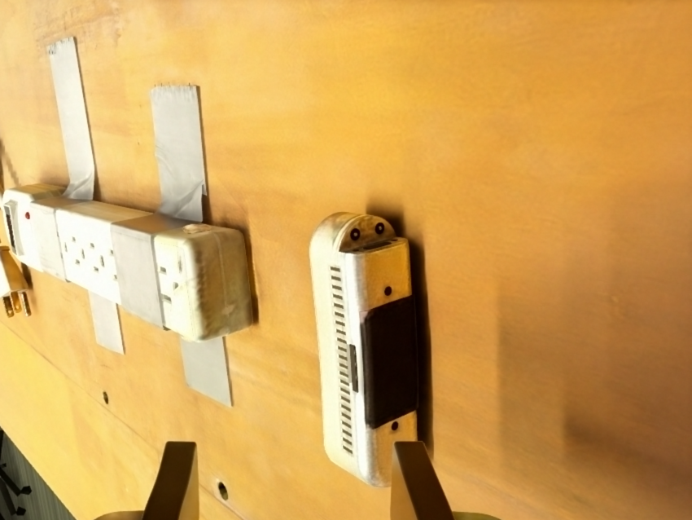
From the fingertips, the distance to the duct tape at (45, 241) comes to 12.6in.
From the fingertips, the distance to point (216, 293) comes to 5.5in.
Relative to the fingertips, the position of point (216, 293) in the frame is higher.
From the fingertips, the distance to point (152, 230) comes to 6.9in.
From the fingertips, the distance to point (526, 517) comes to 3.1in.
